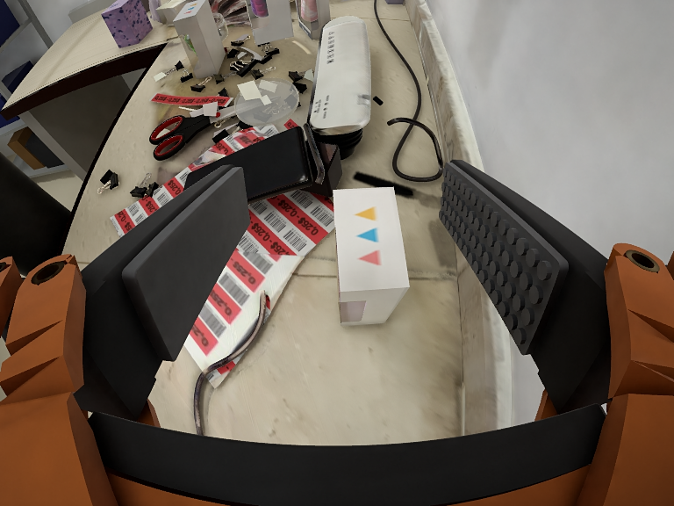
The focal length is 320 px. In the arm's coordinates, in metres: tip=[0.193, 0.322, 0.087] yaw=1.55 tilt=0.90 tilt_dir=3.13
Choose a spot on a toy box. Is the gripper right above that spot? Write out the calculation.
Toy box: pixel (369, 274)
Spot straight below the gripper: (345, 281)
Gap right in the picture ~ 0.016 m
Gap up in the picture ~ 0.004 m
Picture right, in the arm's axes = (cos(yaw), sin(yaw)) = (cos(1.55), sin(1.55)) = (0.021, 1.000)
Picture up, in the arm's axes = (-sin(yaw), cos(yaw)) = (-1.000, 0.021)
Move = gap right * picture right + gap up * picture up = 0.016 * (0.021, 1.000) + 0.004 * (-1.000, 0.021) = (-0.004, 0.016) m
New position = tip + move = (0.193, 0.322) + (-0.004, 0.016) = (0.189, 0.338) m
Distance to move = sqrt((-0.004)**2 + 0.016**2) = 0.016 m
Lined up (within 0.02 m)? 0.016 < 0.02, so yes
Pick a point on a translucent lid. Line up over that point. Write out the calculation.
Translucent lid: pixel (275, 90)
Spot straight below the gripper: (345, 281)
Gap right in the picture ~ -0.106 m
Gap up in the picture ~ 0.352 m
Picture right, in the arm's axes = (cos(yaw), sin(yaw)) = (cos(1.55), sin(1.55)) = (0.021, 1.000)
Picture up, in the arm's axes = (-sin(yaw), cos(yaw)) = (-1.000, 0.021)
Move = gap right * picture right + gap up * picture up = -0.106 * (0.021, 1.000) + 0.352 * (-1.000, 0.021) = (-0.354, -0.099) m
New position = tip + move = (0.193, 0.322) + (-0.354, -0.099) = (-0.161, 0.223) m
Distance to move = sqrt((-0.354)**2 + (-0.099)**2) = 0.368 m
Lined up already (within 0.02 m)? 0.368 >= 0.02, so no
